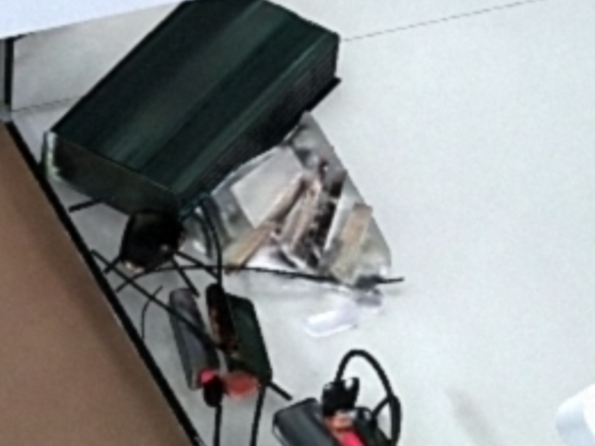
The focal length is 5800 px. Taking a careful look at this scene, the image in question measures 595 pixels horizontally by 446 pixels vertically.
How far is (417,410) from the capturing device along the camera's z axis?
4.27 metres

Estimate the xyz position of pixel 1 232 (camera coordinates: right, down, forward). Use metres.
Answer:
(-0.223, 0.007, 4.357)

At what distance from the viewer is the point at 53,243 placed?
435.3cm

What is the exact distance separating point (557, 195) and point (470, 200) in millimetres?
69

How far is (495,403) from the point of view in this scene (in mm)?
4285

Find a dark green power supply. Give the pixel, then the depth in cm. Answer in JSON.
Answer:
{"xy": [195, 74], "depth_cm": 446.2}

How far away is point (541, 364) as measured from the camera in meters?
4.32

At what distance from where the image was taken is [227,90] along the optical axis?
14.618 feet

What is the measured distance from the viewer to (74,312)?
429.8 centimetres

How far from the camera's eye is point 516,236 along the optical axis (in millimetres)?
4427

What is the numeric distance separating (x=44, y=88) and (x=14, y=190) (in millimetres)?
139

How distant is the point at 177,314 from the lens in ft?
14.07

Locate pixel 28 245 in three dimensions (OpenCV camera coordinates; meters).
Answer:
(-0.202, 0.017, 4.348)
